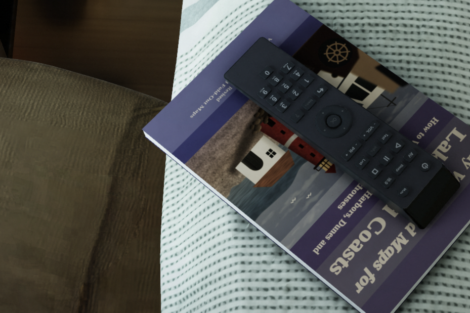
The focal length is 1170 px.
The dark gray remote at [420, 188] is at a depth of 811 millimeters.
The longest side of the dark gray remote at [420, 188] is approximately 188 millimeters.
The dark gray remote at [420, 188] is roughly 47 millimeters across.
